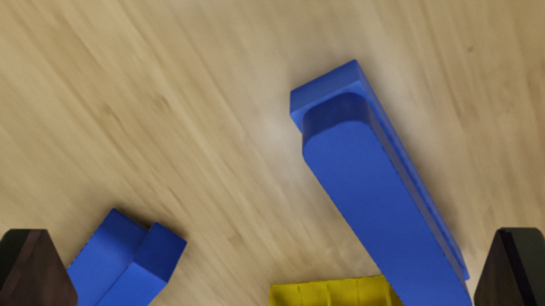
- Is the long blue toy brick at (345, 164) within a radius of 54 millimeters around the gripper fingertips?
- No.
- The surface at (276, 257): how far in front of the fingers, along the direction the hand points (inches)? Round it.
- About 4 inches.
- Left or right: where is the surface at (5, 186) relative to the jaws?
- Left.
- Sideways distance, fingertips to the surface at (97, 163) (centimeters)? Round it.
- 9 centimeters left.
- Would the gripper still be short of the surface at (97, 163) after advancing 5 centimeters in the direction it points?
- Yes.
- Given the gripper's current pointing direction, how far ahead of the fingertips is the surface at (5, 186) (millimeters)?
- About 112 millimeters.
